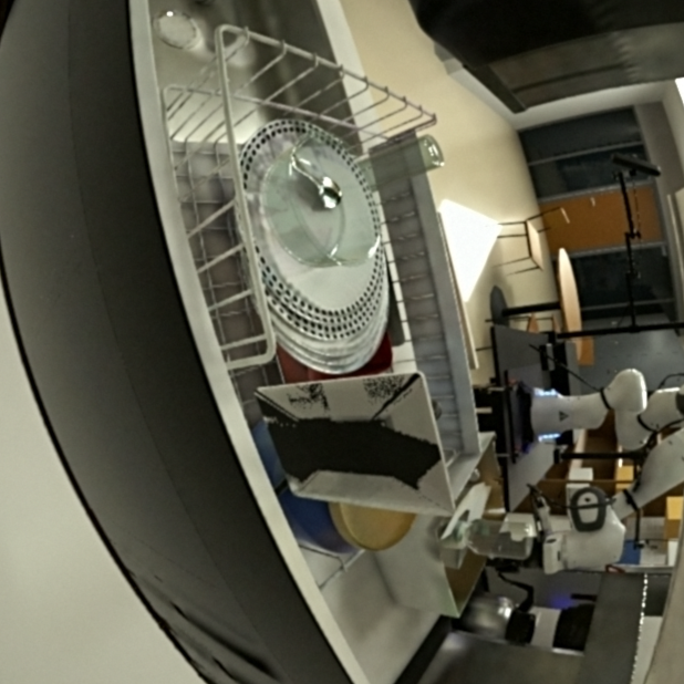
**Question:** What's the distance between the tall drinking glass at [386, 173] and the dinner plate at [277, 304]?
**Answer:** 0.316 meters.

**Question:** how much further is the clear bottle at [477, 536] than the surface at [219, 368] from the cam
**Answer:** 0.259 meters.

**Question:** Now find how far the glass bowl at [286, 205] is from the clear bottle at [477, 536].
**Answer:** 0.526 meters.

**Question:** Compute the norm of the vector from the surface at [155, 340] to the surface at [431, 23].
**Answer:** 0.285 meters.

**Question:** how far the surface at [528, 594] from the surface at [75, 379]
**Answer:** 1.037 meters.

